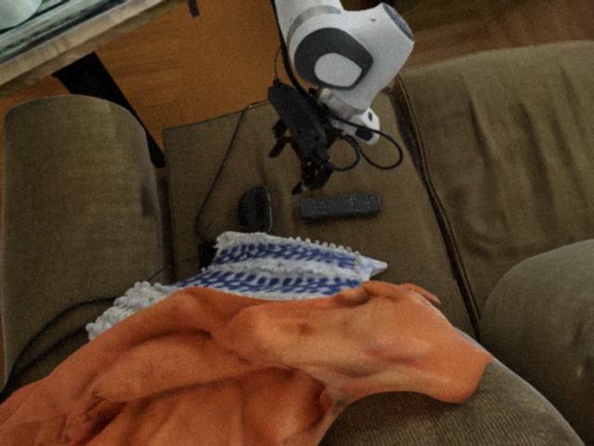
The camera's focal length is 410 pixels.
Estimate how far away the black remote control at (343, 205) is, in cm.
92.2
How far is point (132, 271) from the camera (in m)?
0.653
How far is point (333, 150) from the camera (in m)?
0.956
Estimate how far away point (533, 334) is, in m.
0.596
